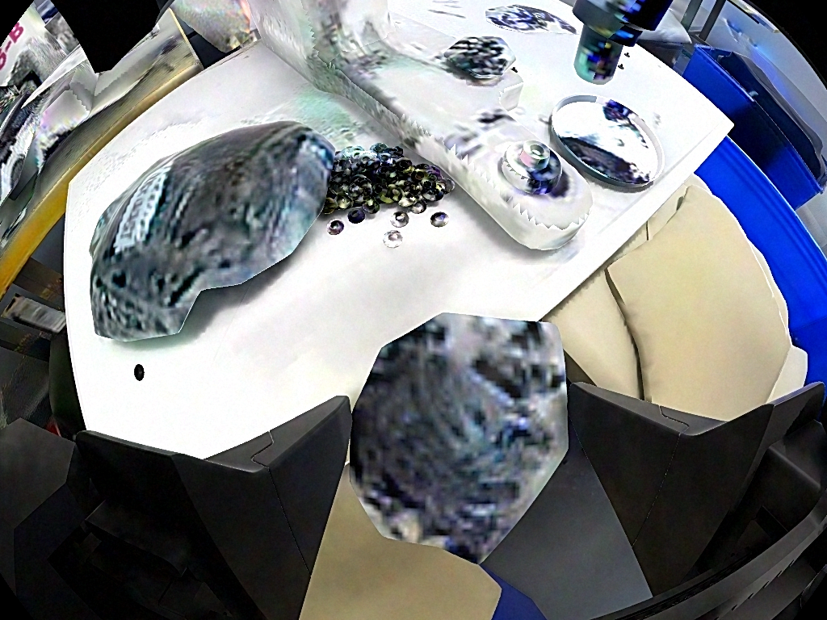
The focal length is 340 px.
Q1. What translation, sideways and vertical only, points the jaws at the white machine near 460,109?
A1. right 0.009 m, then up 0.126 m

Q2. How much does the wrist need to advance for the fingertips to be even with the white machine near 460,109?
A2. 0.088 m

